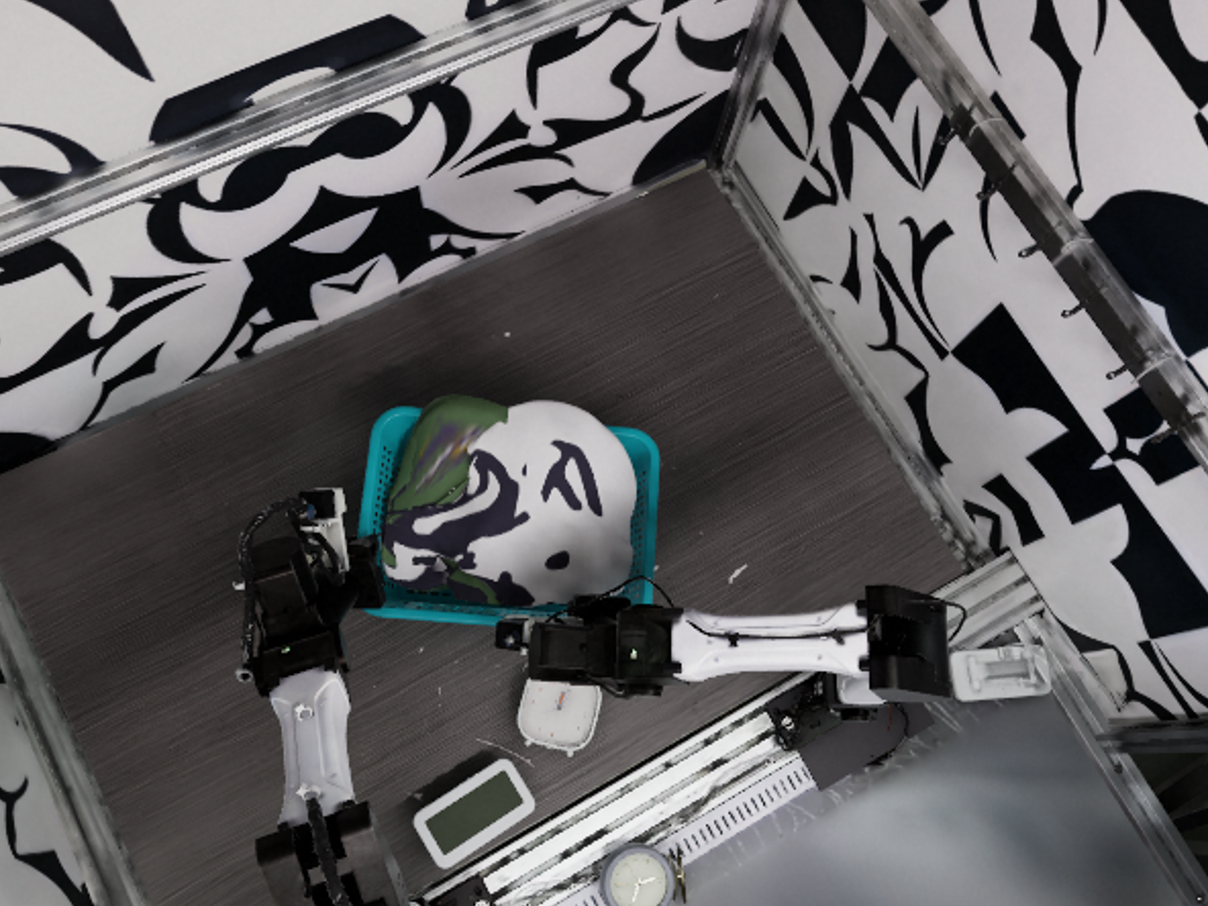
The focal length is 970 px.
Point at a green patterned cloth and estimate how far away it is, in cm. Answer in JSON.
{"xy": [431, 449], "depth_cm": 119.2}
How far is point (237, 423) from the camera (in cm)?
129.1
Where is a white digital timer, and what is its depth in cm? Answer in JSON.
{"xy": [474, 819], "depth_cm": 114.4}
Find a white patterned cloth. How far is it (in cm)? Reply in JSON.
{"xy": [574, 505], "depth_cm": 118.0}
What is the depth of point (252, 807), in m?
1.174
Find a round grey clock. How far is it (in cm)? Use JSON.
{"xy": [647, 886], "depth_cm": 115.6}
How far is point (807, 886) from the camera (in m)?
1.216
